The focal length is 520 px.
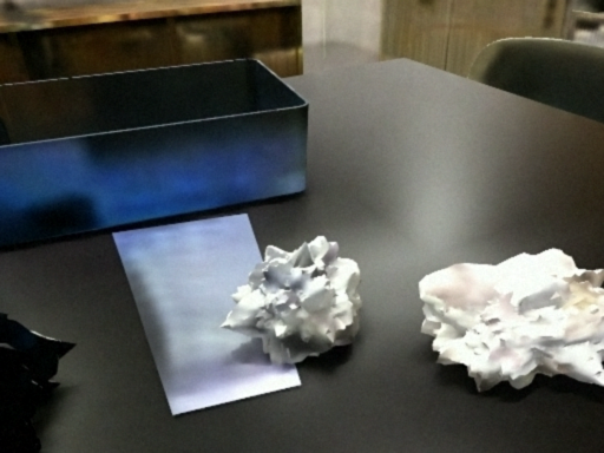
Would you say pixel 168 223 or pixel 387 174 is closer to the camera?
pixel 168 223

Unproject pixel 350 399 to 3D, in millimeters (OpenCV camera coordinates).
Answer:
(41, 144, 435)

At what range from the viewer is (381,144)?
0.897 m

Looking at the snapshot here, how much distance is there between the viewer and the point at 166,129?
2.074 feet

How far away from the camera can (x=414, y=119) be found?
0.996 metres

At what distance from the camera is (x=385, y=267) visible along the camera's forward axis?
592 millimetres

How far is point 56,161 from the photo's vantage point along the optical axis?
0.611 m

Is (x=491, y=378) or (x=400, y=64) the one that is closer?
(x=491, y=378)

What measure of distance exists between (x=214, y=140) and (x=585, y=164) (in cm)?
56.9

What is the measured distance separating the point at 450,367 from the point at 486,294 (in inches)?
2.87

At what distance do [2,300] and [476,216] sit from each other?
56.8 cm

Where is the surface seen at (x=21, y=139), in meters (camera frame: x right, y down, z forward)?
(-0.450, -0.139, 0.840)

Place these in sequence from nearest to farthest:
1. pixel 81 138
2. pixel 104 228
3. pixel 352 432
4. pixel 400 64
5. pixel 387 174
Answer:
pixel 352 432
pixel 81 138
pixel 104 228
pixel 387 174
pixel 400 64

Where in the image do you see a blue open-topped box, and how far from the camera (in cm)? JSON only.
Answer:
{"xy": [253, 152], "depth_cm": 68.7}

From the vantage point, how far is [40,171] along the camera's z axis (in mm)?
612

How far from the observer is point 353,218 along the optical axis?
2.250ft

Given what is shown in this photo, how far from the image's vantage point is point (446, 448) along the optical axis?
393 mm

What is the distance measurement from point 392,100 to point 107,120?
56.7 centimetres
